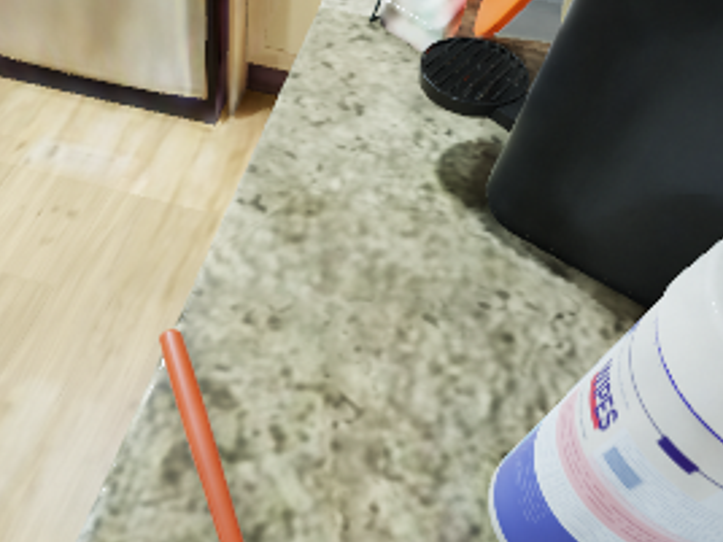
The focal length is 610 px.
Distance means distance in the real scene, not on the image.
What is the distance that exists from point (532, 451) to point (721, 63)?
9.51 inches

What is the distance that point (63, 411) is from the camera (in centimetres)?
121.4

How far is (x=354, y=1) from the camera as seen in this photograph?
758 mm

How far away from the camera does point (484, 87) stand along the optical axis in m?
0.553

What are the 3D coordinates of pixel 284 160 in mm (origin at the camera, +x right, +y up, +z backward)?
(-77, 91, -563)

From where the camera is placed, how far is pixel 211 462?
34.5cm

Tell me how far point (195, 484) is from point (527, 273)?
0.312 meters

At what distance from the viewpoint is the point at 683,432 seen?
23.9cm

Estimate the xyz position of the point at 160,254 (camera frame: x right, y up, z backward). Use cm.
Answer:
(-54.7, 3.4, -156.4)

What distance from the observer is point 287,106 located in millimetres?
615

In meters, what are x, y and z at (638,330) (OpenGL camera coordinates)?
(0.109, -0.029, -0.277)

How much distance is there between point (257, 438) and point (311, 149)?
0.293 metres

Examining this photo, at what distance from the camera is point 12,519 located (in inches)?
40.79

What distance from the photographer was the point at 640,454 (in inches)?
10.14

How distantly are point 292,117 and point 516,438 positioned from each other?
359 mm

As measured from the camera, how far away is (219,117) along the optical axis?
1.973 meters
